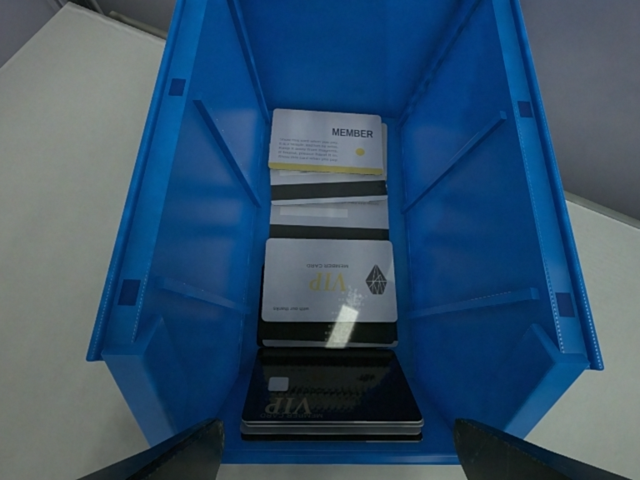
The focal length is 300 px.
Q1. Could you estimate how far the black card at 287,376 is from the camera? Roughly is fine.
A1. Close to 17 cm.

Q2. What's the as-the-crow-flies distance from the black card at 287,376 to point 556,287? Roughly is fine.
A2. About 13 cm, straight-line.

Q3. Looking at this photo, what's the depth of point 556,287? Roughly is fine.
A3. Roughly 10 cm from the viewpoint.

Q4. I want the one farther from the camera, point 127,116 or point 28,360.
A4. That's point 127,116.

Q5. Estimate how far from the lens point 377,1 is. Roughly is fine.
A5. I'd say 17 cm.

